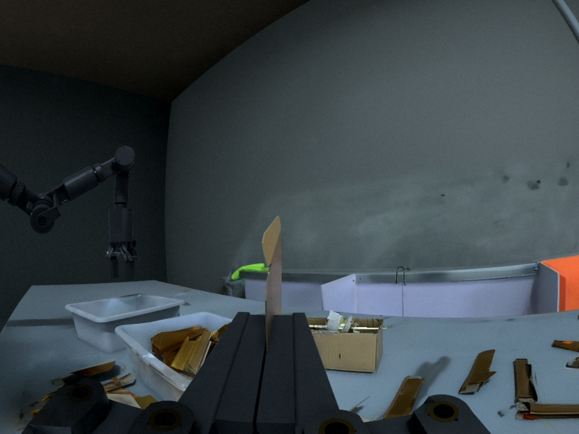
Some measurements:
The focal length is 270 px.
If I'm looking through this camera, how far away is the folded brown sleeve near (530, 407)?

The folded brown sleeve near (530, 407) is at a depth of 0.183 m.

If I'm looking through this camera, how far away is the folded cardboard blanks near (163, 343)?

The folded cardboard blanks near (163, 343) is at a depth of 0.440 m.

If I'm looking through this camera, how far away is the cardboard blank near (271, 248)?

The cardboard blank near (271, 248) is at a depth of 0.099 m.

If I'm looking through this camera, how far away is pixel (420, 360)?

Pixel (420, 360) is at a depth of 0.427 m.

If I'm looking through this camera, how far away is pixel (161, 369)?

Pixel (161, 369) is at a depth of 0.284 m.

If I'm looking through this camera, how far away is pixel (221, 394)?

Pixel (221, 394) is at a depth of 0.049 m.

